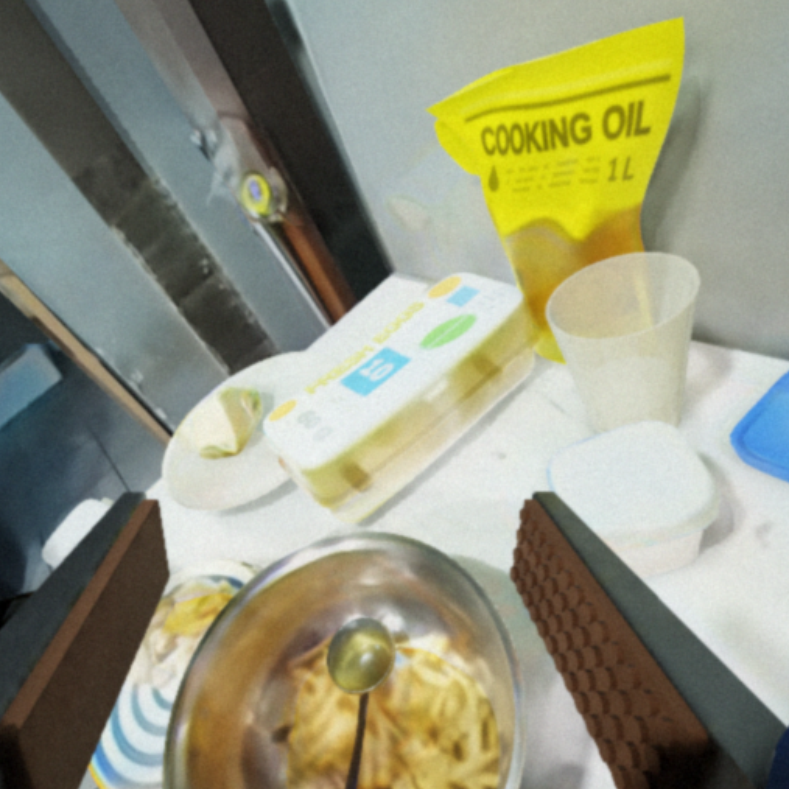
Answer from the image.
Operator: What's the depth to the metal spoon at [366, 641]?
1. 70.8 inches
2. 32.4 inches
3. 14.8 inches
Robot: 3.
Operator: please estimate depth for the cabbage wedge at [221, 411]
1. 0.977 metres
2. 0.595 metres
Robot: 2.
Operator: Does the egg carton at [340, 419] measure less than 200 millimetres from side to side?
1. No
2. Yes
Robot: 2.
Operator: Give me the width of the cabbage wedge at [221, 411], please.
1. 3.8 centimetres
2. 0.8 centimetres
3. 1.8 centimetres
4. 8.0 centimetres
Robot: 4.
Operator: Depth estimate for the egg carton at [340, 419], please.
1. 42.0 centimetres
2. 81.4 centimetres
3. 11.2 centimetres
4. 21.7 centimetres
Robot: 1.
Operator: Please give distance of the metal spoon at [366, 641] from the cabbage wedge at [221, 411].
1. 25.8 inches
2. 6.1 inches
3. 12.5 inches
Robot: 3.
